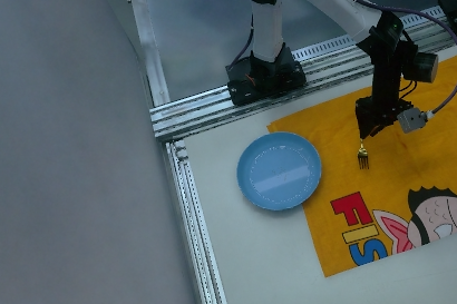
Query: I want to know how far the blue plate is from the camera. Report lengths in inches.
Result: 44.6 inches
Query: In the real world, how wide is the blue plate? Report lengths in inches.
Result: 7.8 inches
